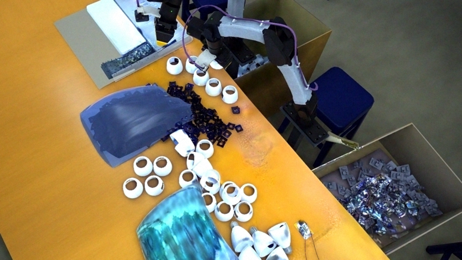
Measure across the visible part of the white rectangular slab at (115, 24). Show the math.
Actual span ≈ 12.7 cm
Edges: (104, 34), (127, 16)
Apparent span = √((127 − 104)² + (34 − 16)²) = 29 px
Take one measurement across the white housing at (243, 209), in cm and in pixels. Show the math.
Actual span ≈ 7.1 cm
Edges: (243, 201), (243, 221)
Apparent span = 221 − 201 = 20 px
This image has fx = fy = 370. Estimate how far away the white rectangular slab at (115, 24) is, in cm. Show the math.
Distance = focal length × actual span ÷ apparent span = 370 × 12.7 ÷ 29 = 162.0 cm
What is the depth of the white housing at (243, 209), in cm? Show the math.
Distance = focal length × actual span ÷ apparent span = 370 × 7.1 ÷ 20 = 131.3 cm
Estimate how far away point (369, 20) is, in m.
2.733
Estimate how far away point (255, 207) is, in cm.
130.2
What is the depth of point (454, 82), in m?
2.521
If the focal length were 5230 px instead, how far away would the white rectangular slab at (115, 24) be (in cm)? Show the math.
Distance = focal length × actual span ÷ apparent span = 5230 × 12.7 ÷ 29 = 2290.4 cm
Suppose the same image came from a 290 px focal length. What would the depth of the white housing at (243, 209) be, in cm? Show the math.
Distance = focal length × actual span ÷ apparent span = 290 × 7.1 ÷ 20 = 103.0 cm
